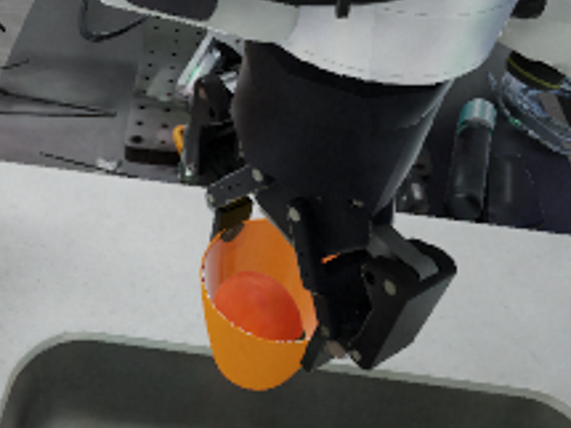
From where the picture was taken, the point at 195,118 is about 12 inches away.
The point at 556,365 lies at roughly 19 inches from the camera.
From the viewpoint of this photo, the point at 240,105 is 10 inches away.
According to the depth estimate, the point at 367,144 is 9 inches from the camera.
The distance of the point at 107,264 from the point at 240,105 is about 10 inches.
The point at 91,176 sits 20 inches from the camera.
